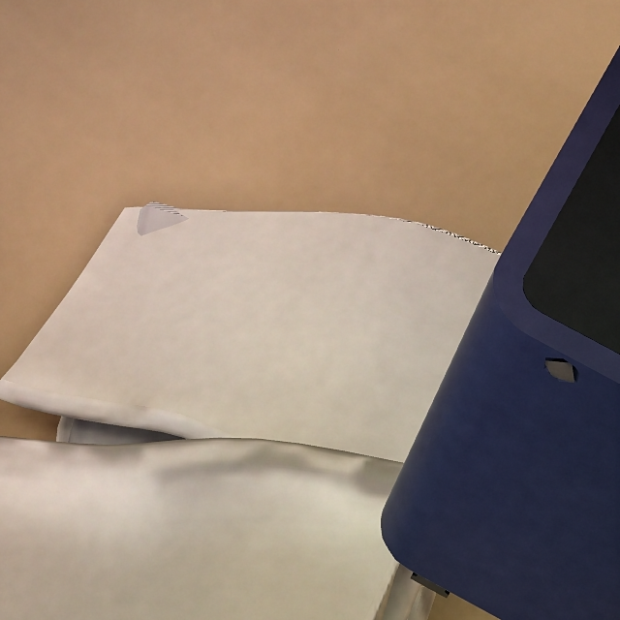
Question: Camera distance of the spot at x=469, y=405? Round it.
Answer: It's roughly 14 inches from the lens.

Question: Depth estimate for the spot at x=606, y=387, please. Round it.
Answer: I'd estimate 13 inches.

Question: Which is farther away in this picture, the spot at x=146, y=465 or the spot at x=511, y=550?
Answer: It would be the spot at x=146, y=465.

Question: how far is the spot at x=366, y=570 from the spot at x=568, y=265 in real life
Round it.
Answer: roughly 6 inches

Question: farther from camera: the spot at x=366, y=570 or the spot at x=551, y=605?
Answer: The spot at x=366, y=570 is further away.

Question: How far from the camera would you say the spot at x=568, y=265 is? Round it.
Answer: About 13 inches from the camera.

